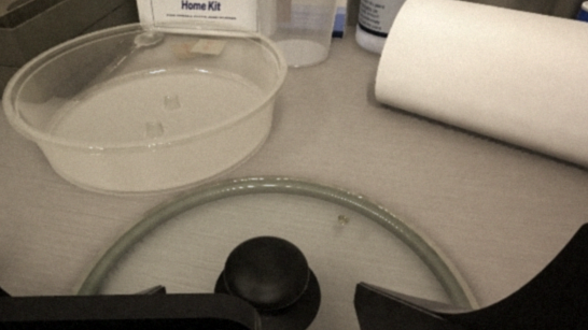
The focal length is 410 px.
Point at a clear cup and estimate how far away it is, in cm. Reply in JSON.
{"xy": [304, 26], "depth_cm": 48.2}
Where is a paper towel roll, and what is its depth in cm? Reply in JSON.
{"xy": [554, 100], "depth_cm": 32.5}
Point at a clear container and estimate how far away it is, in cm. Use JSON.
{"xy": [123, 96], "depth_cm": 47.0}
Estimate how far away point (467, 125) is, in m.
0.381
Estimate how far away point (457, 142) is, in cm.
38.6
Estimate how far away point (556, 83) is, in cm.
32.3
